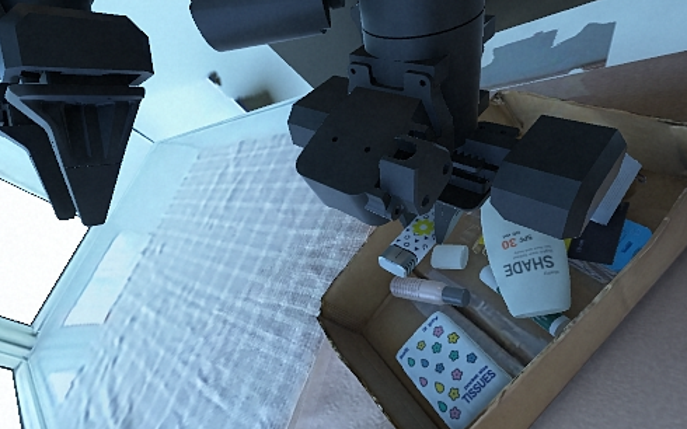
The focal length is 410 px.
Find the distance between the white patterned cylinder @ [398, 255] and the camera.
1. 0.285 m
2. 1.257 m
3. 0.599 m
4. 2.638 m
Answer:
1.
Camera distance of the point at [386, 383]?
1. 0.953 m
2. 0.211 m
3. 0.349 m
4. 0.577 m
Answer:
3.
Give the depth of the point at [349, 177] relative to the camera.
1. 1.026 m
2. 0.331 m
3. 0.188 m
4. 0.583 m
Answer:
3.
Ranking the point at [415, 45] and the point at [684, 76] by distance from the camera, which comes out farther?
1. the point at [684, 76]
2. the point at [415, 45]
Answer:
1.
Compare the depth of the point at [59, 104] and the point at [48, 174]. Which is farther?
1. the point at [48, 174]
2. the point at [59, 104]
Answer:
1.
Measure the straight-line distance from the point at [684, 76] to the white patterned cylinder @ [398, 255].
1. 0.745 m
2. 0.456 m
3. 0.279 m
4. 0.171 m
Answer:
3.
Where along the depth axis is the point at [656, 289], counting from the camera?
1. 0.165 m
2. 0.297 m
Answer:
2.
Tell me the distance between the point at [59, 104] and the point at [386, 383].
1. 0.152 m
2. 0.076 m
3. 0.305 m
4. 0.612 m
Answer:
3.
